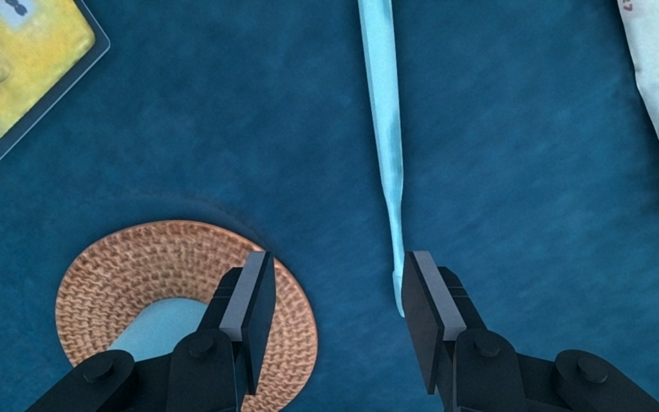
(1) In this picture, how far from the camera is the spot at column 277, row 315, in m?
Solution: 0.217 m.
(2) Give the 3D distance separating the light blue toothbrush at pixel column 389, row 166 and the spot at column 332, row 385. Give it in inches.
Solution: 6.1 in.
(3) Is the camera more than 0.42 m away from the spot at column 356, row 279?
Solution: No.
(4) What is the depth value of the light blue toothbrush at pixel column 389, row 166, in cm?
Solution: 17.5 cm.
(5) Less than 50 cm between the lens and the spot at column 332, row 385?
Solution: Yes.
